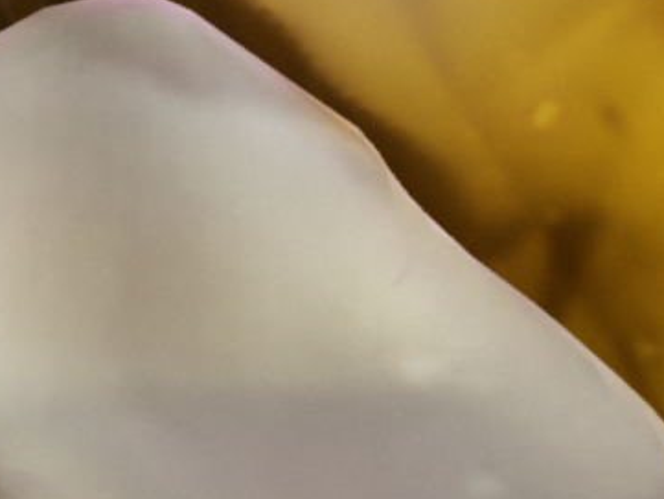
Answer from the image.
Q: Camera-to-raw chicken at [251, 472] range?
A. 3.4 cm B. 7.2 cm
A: B
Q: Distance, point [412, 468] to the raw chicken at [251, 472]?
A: 1.3 cm
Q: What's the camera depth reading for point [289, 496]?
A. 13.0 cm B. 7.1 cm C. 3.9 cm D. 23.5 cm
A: B
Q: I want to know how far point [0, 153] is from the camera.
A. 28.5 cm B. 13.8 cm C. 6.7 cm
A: C
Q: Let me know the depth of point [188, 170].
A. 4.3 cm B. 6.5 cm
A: B
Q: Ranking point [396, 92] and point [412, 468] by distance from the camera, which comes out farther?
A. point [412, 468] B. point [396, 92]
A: B
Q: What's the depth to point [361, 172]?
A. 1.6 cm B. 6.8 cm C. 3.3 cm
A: B
